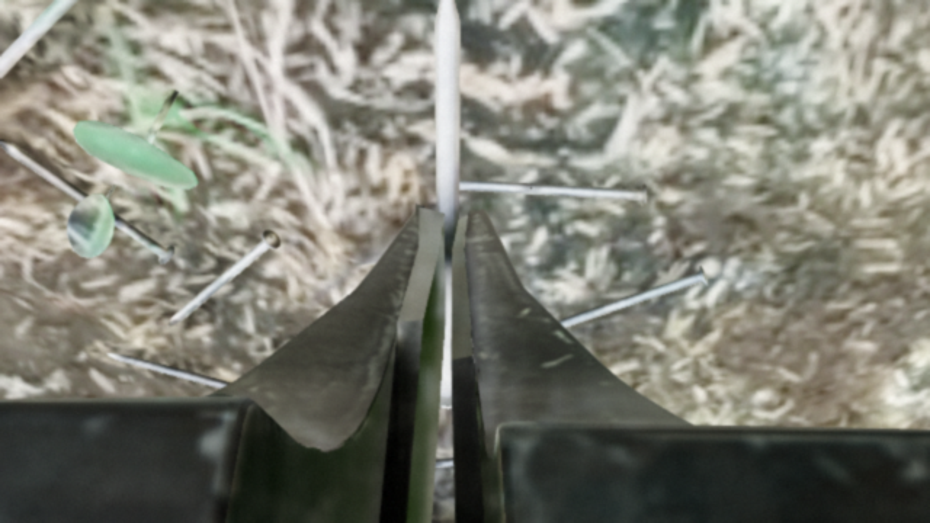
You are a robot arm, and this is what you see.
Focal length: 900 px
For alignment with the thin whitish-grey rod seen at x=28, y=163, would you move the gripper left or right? Left
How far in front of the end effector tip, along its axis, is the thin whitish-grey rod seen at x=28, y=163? Approx. 0.021 meters
